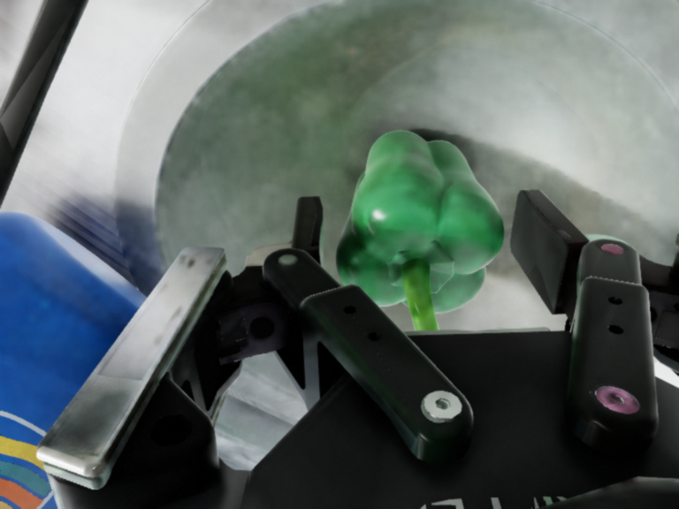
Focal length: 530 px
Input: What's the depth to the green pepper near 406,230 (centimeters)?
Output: 14.2 centimeters
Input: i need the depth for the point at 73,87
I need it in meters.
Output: 0.127 meters
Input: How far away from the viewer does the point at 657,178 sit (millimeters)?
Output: 145 millimeters
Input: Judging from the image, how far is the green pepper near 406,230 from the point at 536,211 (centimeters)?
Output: 3.9 centimeters
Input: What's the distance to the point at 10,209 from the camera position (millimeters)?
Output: 150 millimeters
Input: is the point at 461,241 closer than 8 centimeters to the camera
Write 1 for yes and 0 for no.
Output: 0
